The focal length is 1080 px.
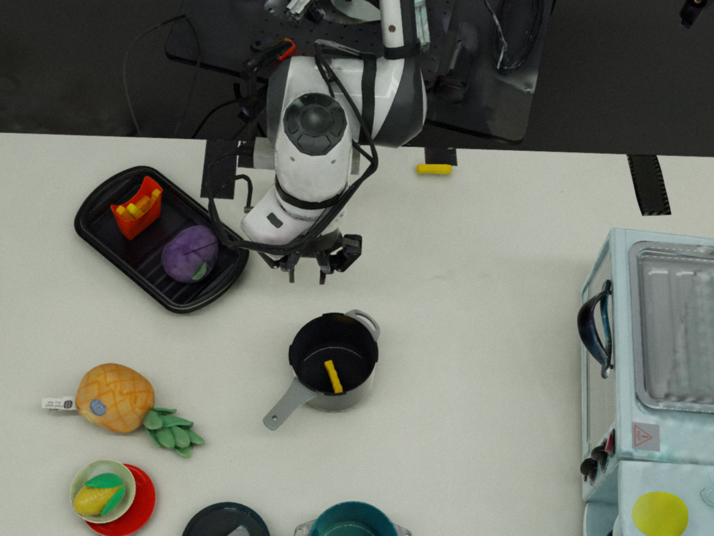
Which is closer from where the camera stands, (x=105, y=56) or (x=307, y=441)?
(x=307, y=441)

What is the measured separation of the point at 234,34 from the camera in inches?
69.76

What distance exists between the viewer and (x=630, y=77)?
9.174 feet

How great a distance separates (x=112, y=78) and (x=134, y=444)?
147.5cm

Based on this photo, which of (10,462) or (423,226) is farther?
(423,226)

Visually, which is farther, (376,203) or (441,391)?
(376,203)

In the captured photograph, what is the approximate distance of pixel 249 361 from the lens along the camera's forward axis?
4.924ft

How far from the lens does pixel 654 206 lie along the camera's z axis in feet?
5.47

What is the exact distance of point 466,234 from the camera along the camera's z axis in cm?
162.2

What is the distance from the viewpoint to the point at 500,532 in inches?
55.40

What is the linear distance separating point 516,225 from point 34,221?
71.7cm

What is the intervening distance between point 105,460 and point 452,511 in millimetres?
453

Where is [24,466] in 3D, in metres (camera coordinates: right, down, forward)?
(-0.433, 0.259, 1.411)

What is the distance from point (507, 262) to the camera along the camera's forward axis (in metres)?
1.60

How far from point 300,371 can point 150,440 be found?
0.729 ft

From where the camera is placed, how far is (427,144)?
2655mm

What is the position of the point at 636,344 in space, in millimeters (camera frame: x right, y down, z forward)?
(341, 93, 1319)
